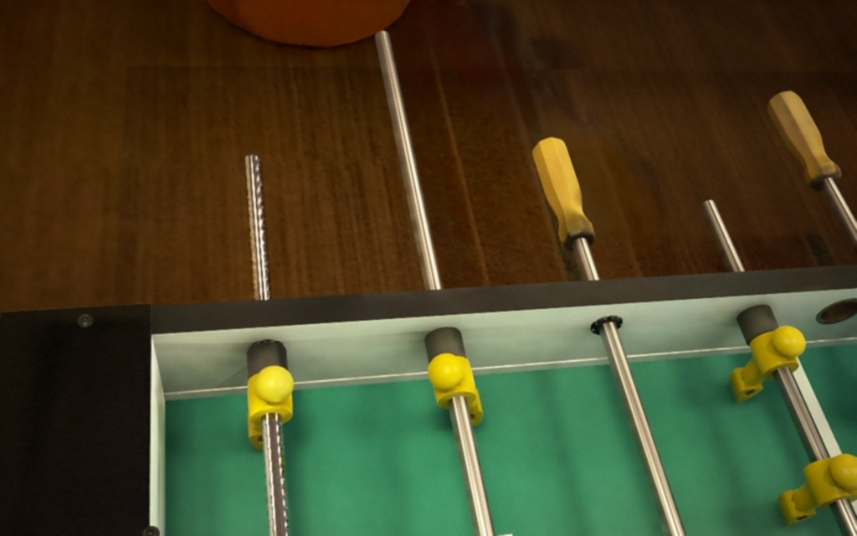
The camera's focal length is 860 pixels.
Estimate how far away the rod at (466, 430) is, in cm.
69.0
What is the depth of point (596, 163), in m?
2.022
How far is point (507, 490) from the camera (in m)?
0.745
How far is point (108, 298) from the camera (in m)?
1.624
